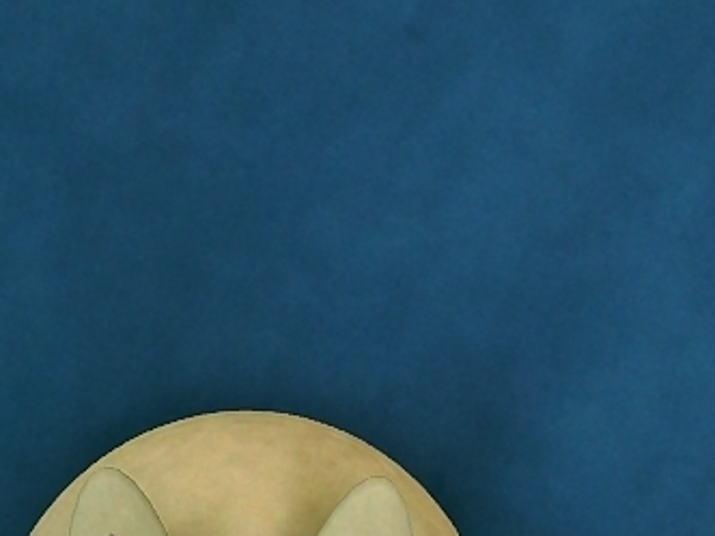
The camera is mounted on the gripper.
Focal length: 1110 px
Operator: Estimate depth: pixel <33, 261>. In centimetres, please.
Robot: ~21.8 cm
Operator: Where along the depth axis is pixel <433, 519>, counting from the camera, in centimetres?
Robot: ~18.1 cm
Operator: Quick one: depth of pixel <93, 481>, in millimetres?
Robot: ~145 mm
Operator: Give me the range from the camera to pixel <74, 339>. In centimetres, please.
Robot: ~22.0 cm
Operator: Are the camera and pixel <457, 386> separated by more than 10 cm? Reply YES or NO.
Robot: YES
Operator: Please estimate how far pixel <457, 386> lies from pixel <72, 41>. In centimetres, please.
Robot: ~10.2 cm
